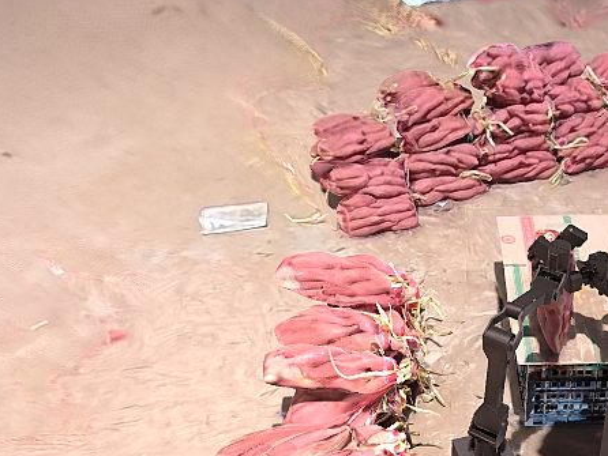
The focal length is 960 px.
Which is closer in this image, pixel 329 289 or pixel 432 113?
pixel 329 289

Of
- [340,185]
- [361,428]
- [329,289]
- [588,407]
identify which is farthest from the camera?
[340,185]

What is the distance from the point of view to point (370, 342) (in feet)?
8.945

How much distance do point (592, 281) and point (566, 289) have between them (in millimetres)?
75

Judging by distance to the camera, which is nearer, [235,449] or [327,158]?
[235,449]

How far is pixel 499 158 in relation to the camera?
13.508ft

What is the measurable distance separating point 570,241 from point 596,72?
2010 mm

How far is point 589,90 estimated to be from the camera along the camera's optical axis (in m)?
4.256

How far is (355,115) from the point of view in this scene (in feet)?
13.827

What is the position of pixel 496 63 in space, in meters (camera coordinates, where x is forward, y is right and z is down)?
(4.087, 0.826, -0.706)

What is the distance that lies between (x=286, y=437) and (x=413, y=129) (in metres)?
1.814

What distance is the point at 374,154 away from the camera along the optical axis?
13.323ft

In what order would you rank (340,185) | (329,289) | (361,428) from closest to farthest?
(361,428) → (329,289) → (340,185)

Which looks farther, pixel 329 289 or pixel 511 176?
pixel 511 176

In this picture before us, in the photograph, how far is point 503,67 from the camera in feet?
13.398

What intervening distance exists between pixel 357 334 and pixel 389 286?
0.593 ft

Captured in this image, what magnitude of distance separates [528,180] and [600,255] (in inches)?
60.14

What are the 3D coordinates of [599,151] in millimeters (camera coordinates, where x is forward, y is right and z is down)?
(4162, 1287, -333)

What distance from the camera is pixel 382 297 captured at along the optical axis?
2.862 metres

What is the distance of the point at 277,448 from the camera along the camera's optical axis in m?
2.514

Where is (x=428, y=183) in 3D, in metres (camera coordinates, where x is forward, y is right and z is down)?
(4.058, 0.528, -0.191)

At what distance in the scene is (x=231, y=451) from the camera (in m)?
2.632

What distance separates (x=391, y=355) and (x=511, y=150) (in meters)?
1.596
